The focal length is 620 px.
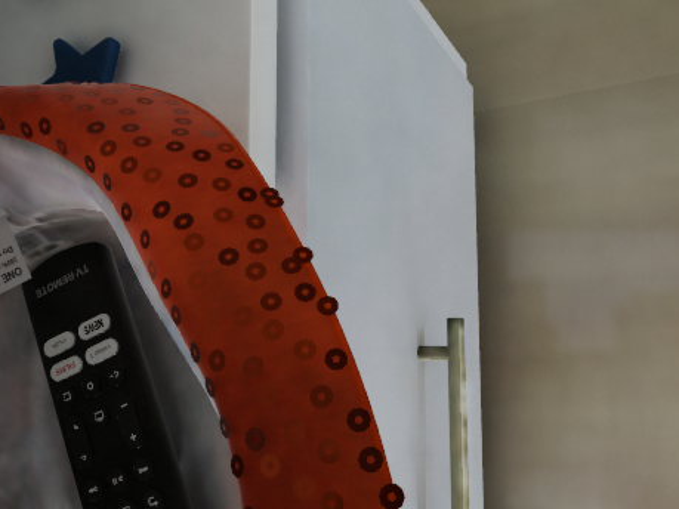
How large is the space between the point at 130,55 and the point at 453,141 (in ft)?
0.80

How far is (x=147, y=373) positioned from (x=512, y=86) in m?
0.49

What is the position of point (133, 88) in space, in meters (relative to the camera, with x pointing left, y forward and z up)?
(0.060, 0.181, 0.049)

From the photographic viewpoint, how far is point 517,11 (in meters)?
0.60

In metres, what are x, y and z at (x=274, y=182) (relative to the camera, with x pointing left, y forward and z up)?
(0.026, 0.246, 0.029)

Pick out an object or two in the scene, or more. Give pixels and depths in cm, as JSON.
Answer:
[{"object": "black remote control", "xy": [93, 330], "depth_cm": 21.8}]

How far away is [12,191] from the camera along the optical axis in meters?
0.19

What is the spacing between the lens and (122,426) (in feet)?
0.69

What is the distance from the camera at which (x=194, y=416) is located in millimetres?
224

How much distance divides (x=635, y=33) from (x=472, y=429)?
381mm

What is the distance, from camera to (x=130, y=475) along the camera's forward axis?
0.21 m

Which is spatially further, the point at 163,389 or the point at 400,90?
the point at 400,90

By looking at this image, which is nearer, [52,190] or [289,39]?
[52,190]

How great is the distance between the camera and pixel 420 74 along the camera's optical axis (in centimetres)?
38.2

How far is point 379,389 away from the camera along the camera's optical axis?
0.985ft

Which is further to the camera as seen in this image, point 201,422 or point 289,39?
point 289,39

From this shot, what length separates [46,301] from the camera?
0.23m

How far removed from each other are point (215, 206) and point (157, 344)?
109 millimetres
